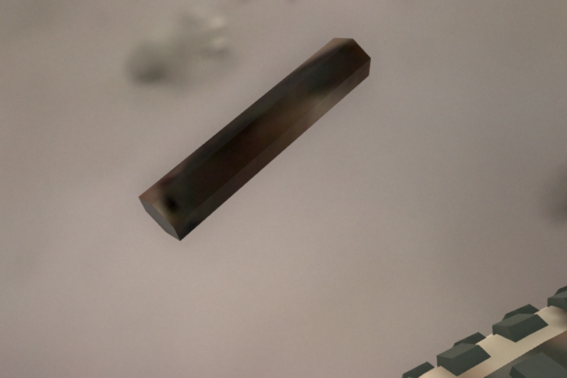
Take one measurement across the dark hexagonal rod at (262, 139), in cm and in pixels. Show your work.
Real span ≈ 1.5 cm
Edge pixels: (240, 114), (277, 156)
Apparent span = √((277 − 240)² + (156 − 114)²) = 56 px
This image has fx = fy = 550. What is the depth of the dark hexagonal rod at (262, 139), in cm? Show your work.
Depth = focal length × real span / apparent span = 550 × 1.5 / 56 = 14.7 cm
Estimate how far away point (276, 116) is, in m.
0.144
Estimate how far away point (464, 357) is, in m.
0.085
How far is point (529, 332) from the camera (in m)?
0.087
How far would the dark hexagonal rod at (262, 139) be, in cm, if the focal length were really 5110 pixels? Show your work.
Depth = focal length × real span / apparent span = 5110 × 1.5 / 56 = 136.9 cm
